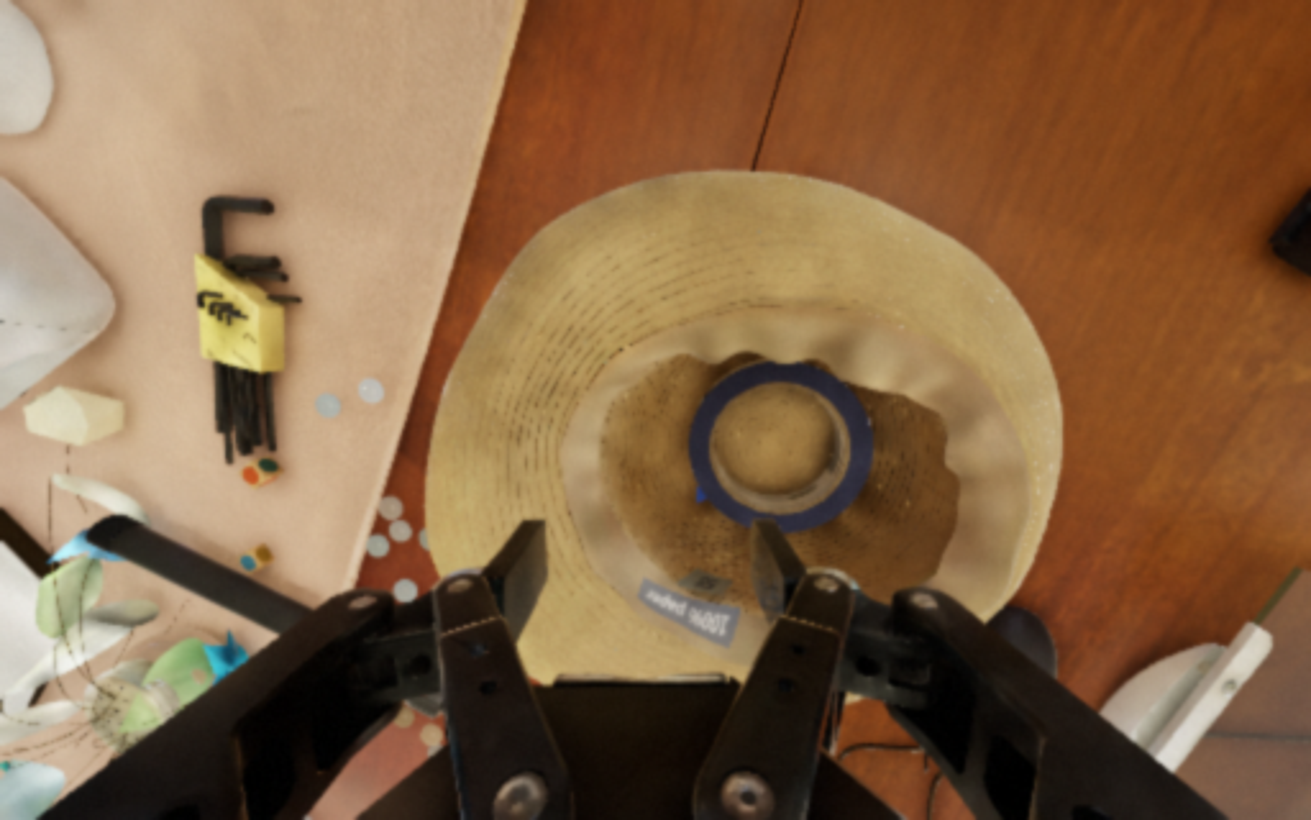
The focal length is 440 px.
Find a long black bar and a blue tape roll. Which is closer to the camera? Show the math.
Long black bar: pixel (229, 582), depth ≈ 34.7 cm
Blue tape roll: pixel (825, 493), depth ≈ 26.7 cm
Depths: 26.7 < 34.7
Closer: blue tape roll
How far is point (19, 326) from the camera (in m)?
0.291
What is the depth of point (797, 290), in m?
0.187
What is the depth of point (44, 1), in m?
0.311
